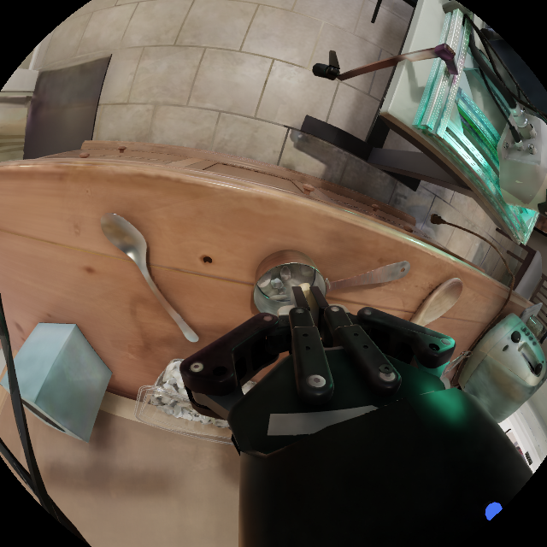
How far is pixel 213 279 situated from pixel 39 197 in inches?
8.52

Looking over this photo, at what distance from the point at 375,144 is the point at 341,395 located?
3.303ft

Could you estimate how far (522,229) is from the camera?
0.318 m

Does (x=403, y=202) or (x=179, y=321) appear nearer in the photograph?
(x=179, y=321)

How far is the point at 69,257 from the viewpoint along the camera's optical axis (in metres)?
0.175

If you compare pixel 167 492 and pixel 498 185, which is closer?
pixel 167 492

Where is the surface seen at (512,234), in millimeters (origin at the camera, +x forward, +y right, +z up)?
(355, 639, 104)

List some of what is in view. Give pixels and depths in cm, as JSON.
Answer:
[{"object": "wooden spoon", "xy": [432, 309], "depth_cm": 24.8}, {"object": "metal spoon", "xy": [132, 241], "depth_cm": 17.4}, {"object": "light blue tissue box", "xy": [61, 380], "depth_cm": 17.0}]

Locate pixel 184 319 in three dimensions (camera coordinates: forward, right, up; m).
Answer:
(0.228, -0.096, -0.049)

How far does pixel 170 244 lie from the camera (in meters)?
0.182

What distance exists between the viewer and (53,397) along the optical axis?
148 millimetres

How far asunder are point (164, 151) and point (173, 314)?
0.868 m

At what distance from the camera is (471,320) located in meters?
0.292

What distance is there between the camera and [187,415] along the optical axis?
0.258m

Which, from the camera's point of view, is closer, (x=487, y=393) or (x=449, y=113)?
(x=449, y=113)

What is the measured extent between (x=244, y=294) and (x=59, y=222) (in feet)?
0.701

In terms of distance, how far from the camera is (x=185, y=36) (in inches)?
21.63

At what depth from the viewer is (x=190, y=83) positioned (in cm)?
69.0
